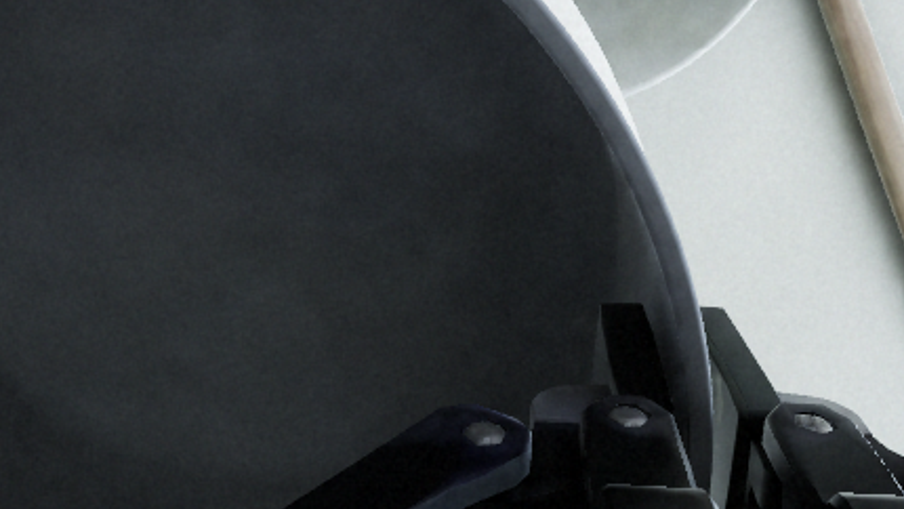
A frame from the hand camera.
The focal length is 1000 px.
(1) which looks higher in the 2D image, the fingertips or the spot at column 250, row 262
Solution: the spot at column 250, row 262
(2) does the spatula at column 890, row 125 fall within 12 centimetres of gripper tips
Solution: nope
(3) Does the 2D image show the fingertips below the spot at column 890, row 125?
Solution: yep
